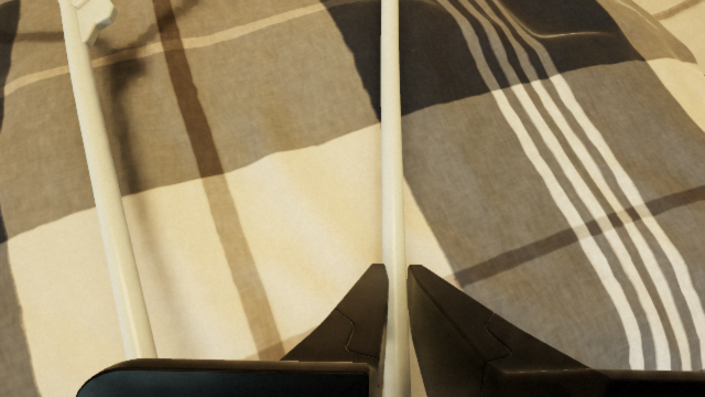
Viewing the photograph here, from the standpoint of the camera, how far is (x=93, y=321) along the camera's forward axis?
0.423 ft

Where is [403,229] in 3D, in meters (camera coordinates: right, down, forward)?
(0.016, 0.010, 0.108)

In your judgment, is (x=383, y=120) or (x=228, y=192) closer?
(x=383, y=120)

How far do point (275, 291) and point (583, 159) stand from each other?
149mm

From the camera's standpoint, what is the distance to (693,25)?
360 mm

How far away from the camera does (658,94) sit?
0.594ft

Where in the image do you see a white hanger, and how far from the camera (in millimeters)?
(114, 228), 105 millimeters

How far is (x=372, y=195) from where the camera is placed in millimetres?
151

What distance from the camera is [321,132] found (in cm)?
15.9

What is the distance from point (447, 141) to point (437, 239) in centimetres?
4.6

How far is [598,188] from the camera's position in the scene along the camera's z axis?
0.524 feet

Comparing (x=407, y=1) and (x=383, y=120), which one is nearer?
(x=383, y=120)

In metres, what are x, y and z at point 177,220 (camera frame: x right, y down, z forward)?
(-0.067, 0.008, 0.136)

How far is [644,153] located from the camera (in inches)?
6.59

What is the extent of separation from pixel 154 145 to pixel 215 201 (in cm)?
3.7

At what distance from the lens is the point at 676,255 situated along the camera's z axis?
152 mm

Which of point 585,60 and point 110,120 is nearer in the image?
point 110,120

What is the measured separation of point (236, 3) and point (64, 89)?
9.2 centimetres
